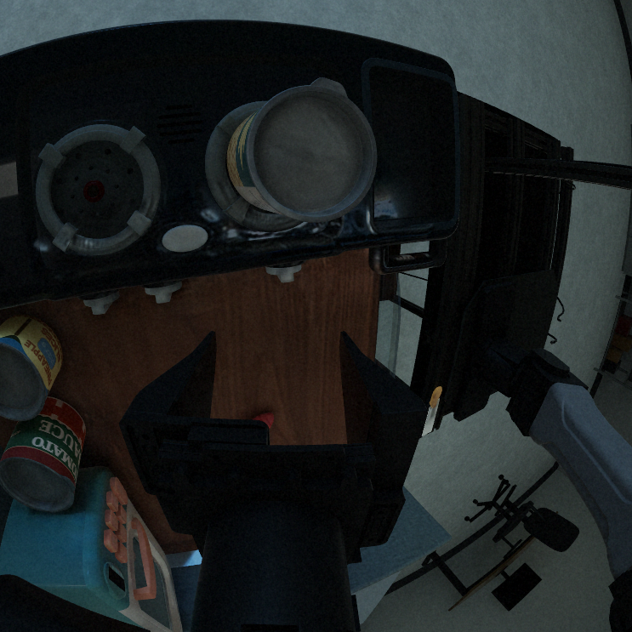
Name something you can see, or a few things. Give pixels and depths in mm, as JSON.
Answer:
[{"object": "grey oval button", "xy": [183, 242], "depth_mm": 186}, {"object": "yellow pineapple can", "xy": [48, 361], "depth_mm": 179}, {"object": "tomato sauce can", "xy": [31, 436], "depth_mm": 169}, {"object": "black toy stove", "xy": [118, 150], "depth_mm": 150}]

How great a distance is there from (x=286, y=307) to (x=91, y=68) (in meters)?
0.236

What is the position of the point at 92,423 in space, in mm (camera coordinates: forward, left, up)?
(243, 201, -103)

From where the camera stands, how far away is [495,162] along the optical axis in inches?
14.14

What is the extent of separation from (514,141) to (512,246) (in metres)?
0.148

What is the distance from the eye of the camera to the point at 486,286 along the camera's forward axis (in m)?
0.373

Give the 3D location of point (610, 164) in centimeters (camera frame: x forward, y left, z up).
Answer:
(22.9, -32.3, 15.2)

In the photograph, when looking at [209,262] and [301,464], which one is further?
[209,262]

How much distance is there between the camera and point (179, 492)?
10.5 cm

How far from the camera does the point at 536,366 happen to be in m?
0.305

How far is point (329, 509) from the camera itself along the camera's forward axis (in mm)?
113

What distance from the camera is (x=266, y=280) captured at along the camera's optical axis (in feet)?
0.876

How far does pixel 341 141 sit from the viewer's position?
150mm

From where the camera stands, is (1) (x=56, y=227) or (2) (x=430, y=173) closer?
(1) (x=56, y=227)

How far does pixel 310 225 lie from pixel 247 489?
17.1 cm

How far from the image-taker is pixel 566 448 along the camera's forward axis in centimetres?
22.1

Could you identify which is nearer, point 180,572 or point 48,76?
point 48,76

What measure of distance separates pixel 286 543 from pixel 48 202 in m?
0.206
